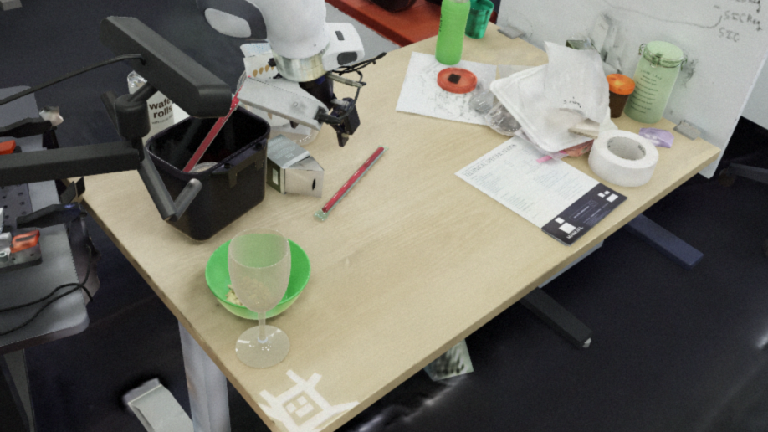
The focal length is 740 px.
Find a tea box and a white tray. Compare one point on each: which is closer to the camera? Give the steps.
Tea box: at (289, 165), depth ≈ 133.4 cm
White tray: at (535, 115), depth ≈ 155.5 cm
Compare the depths: 133.4 < 155.5
Closer to the camera: tea box
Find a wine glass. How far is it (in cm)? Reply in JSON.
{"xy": [266, 280], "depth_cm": 95.0}
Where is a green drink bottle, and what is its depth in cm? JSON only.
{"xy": [453, 30], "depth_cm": 173.7}
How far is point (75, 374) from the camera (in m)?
1.869
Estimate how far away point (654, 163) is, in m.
1.497
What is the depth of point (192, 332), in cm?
111.8
